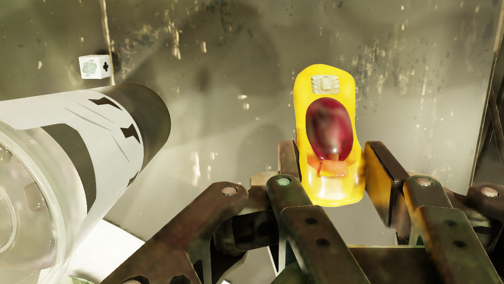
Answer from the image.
What's the minimum gripper opening that fits around the white die, in centimeters? No need to be exact.
Answer:
Roughly 2cm
